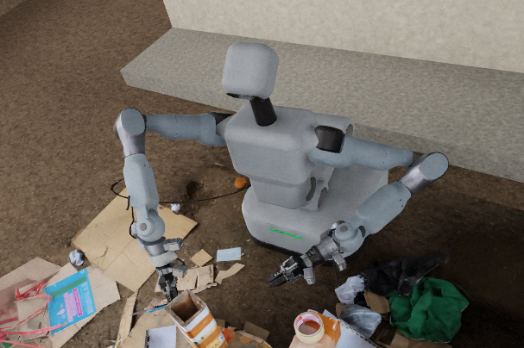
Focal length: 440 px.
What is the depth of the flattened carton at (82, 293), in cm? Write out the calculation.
True span ≈ 35.7 cm
Opposite edges: (49, 311), (112, 278)
Span in pixels = √((112 − 49)² + (311 − 278)²) = 71 px
Distance from the camera = focal length × true span ÷ span in pixels = 440 × 35.7 ÷ 71 = 221.2 cm
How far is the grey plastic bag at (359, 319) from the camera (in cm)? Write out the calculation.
True span ≈ 15.2 cm
Opposite edges: (341, 310), (376, 327)
Span in pixels = √((376 − 341)² + (327 − 310)²) = 39 px
Distance from the camera = focal length × true span ÷ span in pixels = 440 × 15.2 ÷ 39 = 171.5 cm
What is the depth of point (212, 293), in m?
2.070
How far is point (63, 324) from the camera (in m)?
2.187
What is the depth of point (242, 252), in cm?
220.2
